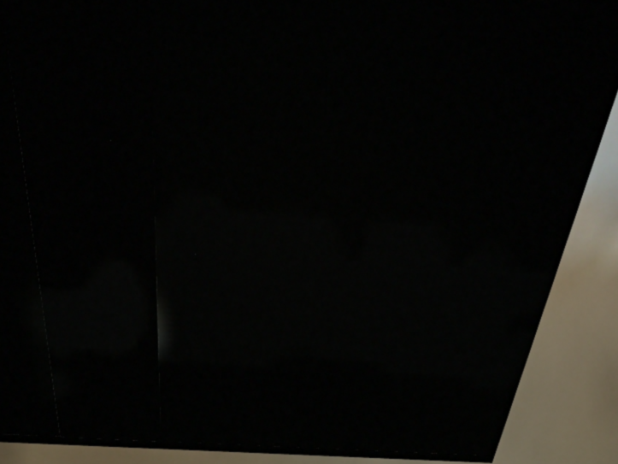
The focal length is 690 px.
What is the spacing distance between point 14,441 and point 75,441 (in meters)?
0.27

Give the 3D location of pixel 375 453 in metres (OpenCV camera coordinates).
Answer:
(0.306, 1.016, 3.174)

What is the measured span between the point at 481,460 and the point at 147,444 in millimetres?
1536

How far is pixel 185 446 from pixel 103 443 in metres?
0.36

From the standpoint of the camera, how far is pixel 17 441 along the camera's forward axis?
307.8cm

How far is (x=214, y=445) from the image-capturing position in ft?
10.24

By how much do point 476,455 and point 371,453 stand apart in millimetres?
490

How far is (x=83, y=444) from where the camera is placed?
309.9cm

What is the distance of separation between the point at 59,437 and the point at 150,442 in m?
0.40

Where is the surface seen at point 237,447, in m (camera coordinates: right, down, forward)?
(-0.325, 0.974, 3.131)

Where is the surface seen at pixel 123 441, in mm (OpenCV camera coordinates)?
(-828, 935, 3093)

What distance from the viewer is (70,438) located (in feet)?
10.10

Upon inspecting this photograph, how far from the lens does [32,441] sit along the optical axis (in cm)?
308.0

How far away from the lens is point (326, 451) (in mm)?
3160

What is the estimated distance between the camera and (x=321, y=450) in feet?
10.36

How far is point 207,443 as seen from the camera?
10.219 ft

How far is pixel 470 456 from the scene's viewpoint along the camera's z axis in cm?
320.1

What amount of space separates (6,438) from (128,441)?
1.752 ft
